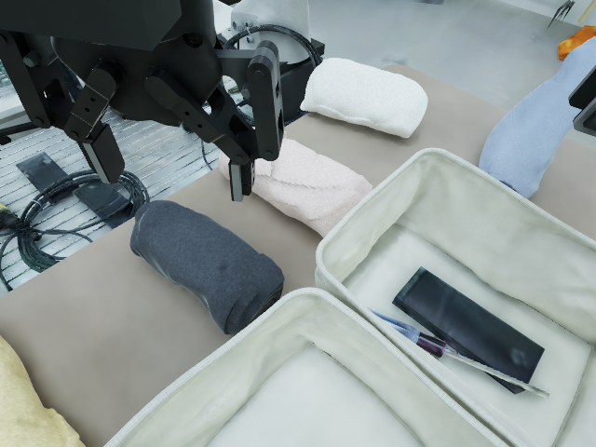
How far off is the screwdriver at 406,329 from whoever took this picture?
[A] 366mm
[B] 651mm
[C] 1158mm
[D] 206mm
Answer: A
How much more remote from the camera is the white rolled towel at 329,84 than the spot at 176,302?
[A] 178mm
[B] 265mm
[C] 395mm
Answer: A
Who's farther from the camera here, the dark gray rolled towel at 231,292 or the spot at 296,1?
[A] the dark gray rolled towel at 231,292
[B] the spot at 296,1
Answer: B
